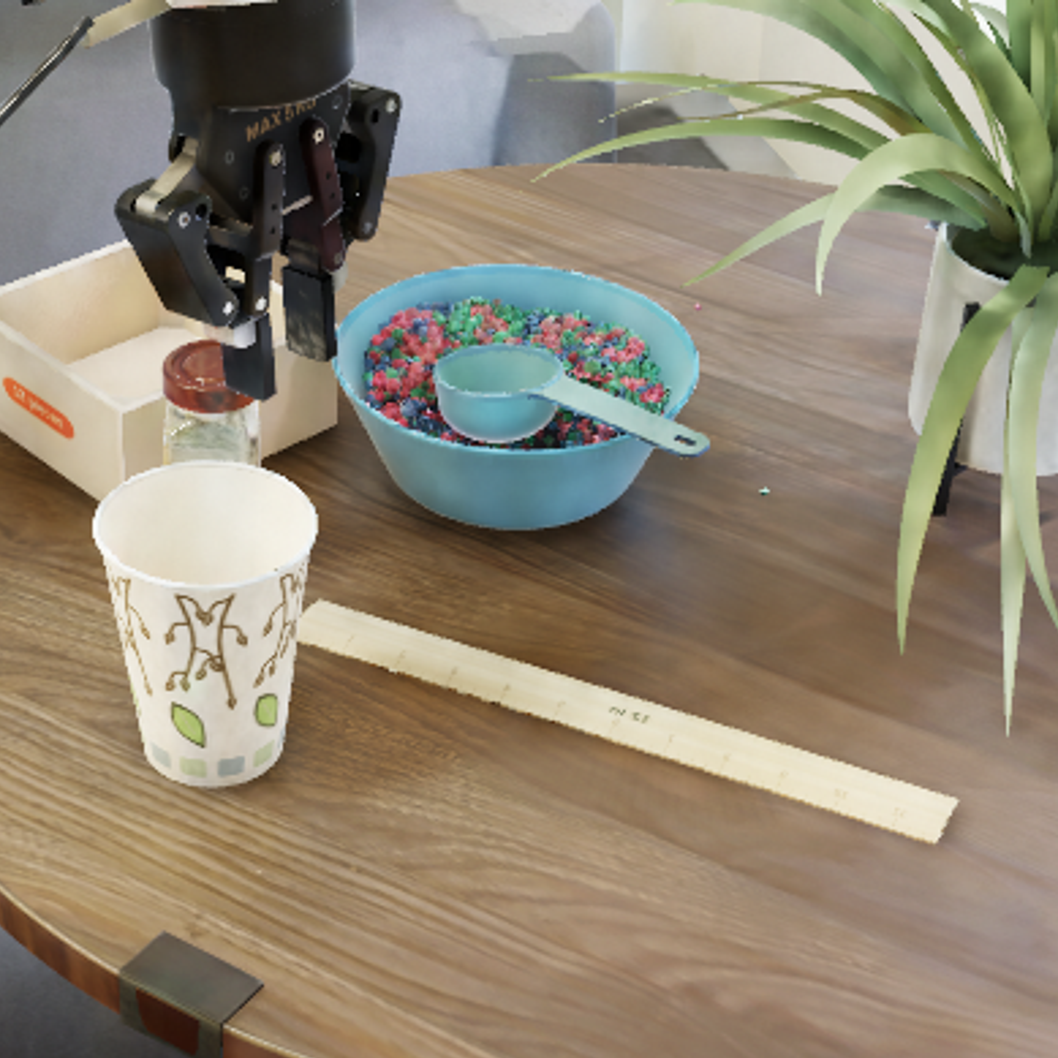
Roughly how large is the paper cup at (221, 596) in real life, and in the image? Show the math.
Actual size ≈ 13.1 cm
Opposite edges: (190, 462), (263, 771)
Size in pixels = √((263 − 190)² + (771 − 462)²) = 318 px
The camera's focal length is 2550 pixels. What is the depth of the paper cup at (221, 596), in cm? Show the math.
Depth = focal length × actual size / size in pixels = 2550 × 13.1 / 318 = 105.0 cm
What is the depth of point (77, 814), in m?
1.033
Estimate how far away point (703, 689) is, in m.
1.117
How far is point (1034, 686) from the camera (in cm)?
112.9
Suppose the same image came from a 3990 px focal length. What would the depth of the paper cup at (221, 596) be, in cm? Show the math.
Depth = focal length × actual size / size in pixels = 3990 × 13.1 / 318 = 164.4 cm
